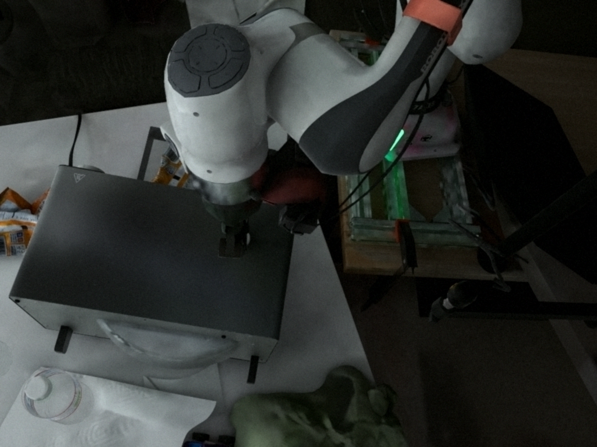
Prompt: In the actual world, point (373,412) is how far from point (537,444) (cm)?
Response: 108.4 centimetres.

Prompt: Which of these two is further from the camera: point (401,83), the water bottle at (74,401)?
Response: The water bottle at (74,401).

Prompt: What is the depth value of point (359,388) (cm)?
Response: 87.0 centimetres.

Prompt: What distance is point (442,315) from the camera at (cm)?
Response: 64.5 centimetres.

Prompt: Calculate the distance from point (401,83) to the water bottle at (74,401). In cm, please.
Response: 58.8 centimetres.

